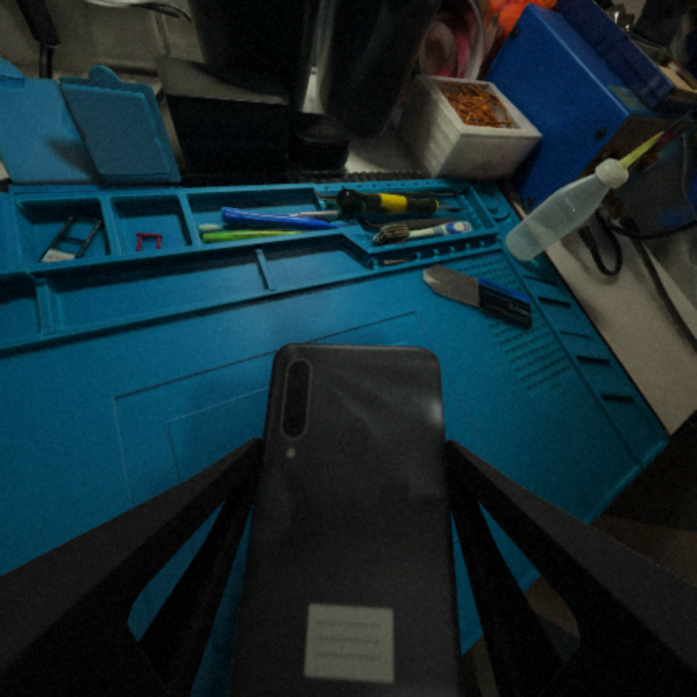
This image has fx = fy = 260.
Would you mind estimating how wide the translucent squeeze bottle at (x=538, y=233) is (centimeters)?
3.6 centimeters

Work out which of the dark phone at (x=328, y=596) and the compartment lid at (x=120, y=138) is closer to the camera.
the dark phone

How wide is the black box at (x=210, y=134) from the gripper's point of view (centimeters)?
7.6 centimeters

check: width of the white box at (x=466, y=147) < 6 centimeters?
no

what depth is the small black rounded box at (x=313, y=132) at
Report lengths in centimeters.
21.6 centimeters

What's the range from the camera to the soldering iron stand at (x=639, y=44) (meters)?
0.240 meters

